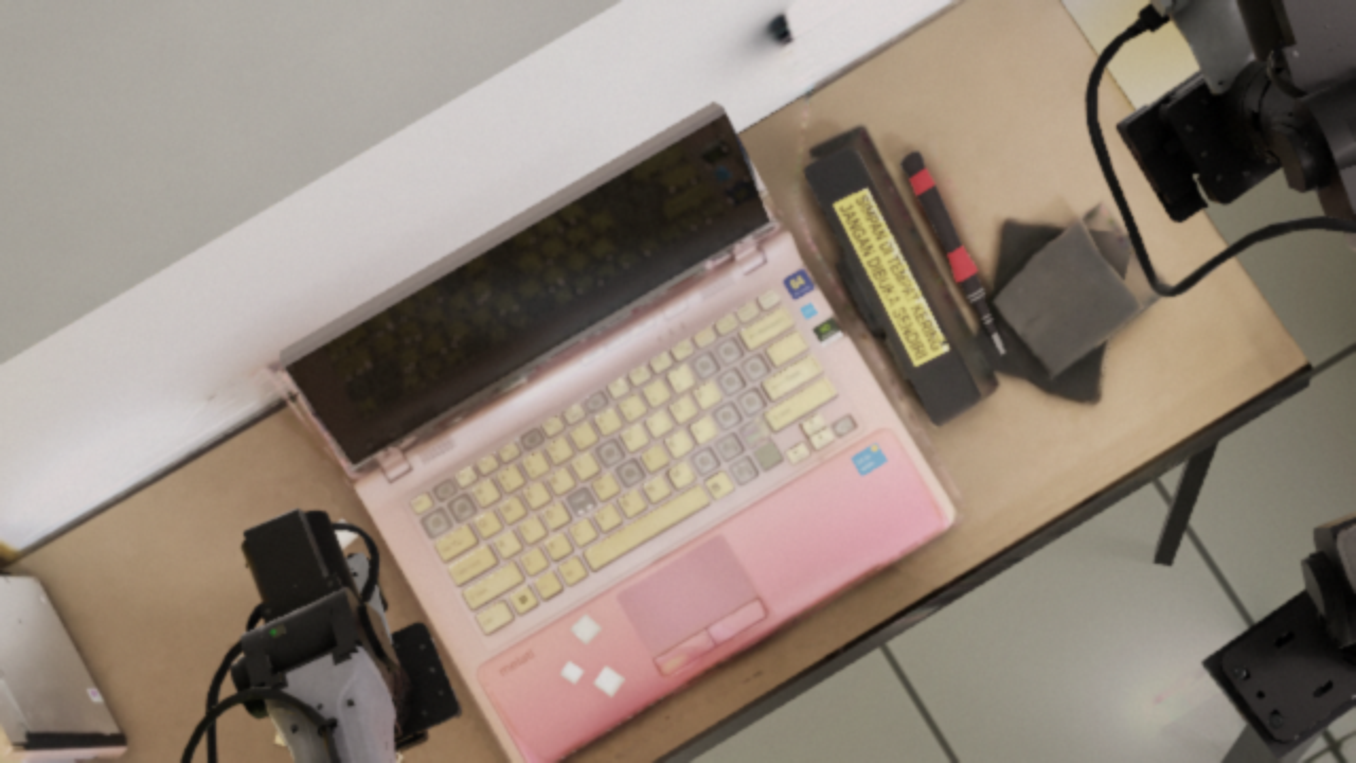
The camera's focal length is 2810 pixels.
Does the long black box at x=880, y=278 stretch wider than 0.22 feet? (Y/N)
N
depth of the long black box at x=880, y=278
Roughly is fine. Say it as you would aloud.
six feet
Tell me the distance from the viewpoint to the dark gray cloth at x=1094, y=365. Roughly is fine. Say it as you would aloud.
six feet
Depth reading at the pink laptop at x=545, y=484? Roughly is fine. Say it as you would aloud.
six feet
